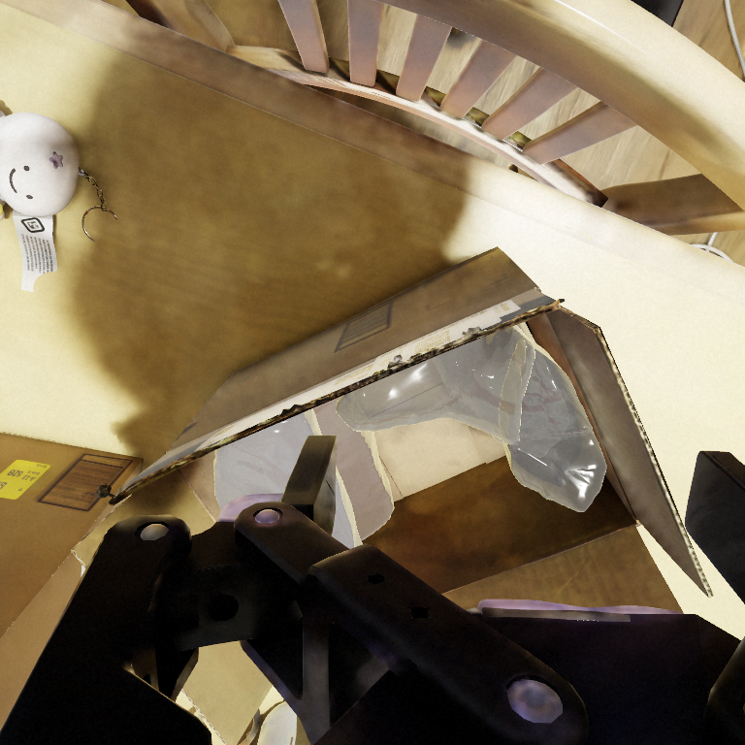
the white plush toy at (43, 148) distance along gripper axis (centimetres): 26.1
the white plush toy at (43, 148) side-to-side offset relative to the gripper (centimetres; count right as positive): -25.8
fingertips → the surface at (379, 137) (centimetres): 33.0
the surface at (395, 244) offset left or right of the gripper (centimetres; use signs: + is right): -3.4
the surface at (72, 36) horizontal side vs hand: left
the surface at (72, 36) approach depth from the fingertips (centimetres): 30.8
the surface at (395, 244) forward offset from the gripper tips along the approach axis (centimetres): 31.6
